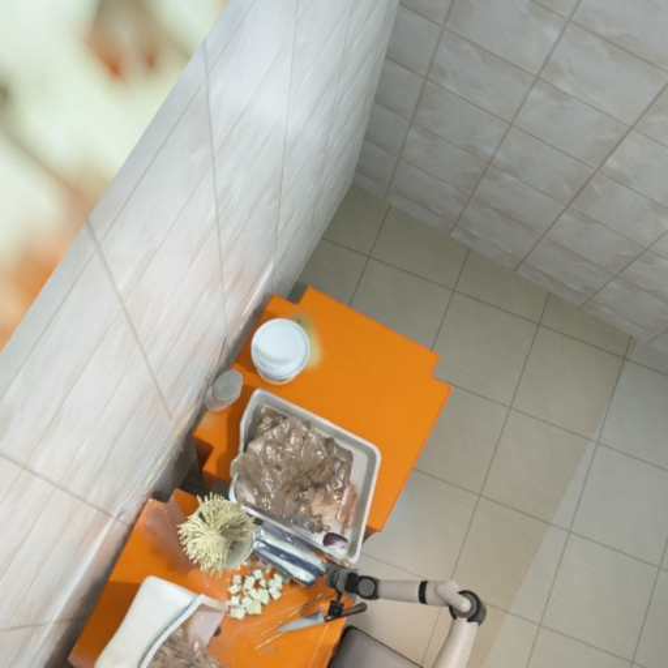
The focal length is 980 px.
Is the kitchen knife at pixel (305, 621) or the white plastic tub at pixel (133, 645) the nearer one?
The closer one is the white plastic tub.

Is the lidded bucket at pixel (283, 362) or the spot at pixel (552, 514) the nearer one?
The closer one is the lidded bucket at pixel (283, 362).

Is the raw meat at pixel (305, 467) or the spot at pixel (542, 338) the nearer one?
The closer one is the raw meat at pixel (305, 467).

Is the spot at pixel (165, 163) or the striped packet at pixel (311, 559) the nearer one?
The closer one is the spot at pixel (165, 163).

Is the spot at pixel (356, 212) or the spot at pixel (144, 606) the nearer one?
The closer one is the spot at pixel (144, 606).

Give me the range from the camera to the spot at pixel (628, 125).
I'd say 287 cm.

